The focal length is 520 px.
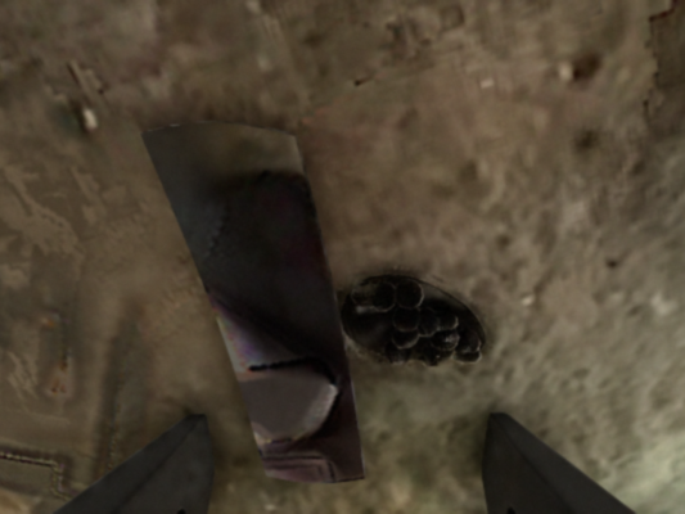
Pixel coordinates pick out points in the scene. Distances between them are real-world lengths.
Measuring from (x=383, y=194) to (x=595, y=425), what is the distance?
0.056 metres

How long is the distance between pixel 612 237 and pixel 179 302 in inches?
2.56

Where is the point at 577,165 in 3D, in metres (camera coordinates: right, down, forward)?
(0.032, -0.012, 0.069)

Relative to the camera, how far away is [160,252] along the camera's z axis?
3.03 inches

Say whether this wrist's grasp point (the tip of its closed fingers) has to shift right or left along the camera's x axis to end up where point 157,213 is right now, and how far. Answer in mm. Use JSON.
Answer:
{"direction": "left", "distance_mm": 27}

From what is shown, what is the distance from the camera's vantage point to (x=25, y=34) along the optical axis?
65mm

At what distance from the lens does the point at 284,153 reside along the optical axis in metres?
0.069

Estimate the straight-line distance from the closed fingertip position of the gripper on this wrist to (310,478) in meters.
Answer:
0.010

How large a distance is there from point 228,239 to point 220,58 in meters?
0.024

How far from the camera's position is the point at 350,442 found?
0.089 metres

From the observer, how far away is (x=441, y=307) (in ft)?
0.257

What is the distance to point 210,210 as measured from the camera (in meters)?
0.072

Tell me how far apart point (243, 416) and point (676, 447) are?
76mm

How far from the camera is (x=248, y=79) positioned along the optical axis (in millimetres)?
66

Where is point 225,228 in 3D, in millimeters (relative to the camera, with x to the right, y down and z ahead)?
(-16, -4, 73)

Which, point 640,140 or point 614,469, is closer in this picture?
point 640,140

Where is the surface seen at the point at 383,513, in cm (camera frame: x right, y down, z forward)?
(0.8, 4.9, 9.8)

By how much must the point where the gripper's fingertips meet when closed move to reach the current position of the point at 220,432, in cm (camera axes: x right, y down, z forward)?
(-2.2, -0.2, 0.0)

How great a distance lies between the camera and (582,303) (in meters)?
0.078

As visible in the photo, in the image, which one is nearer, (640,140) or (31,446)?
(640,140)

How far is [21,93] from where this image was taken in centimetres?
6.8

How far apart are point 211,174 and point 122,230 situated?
17mm

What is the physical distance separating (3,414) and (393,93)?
8.4 centimetres
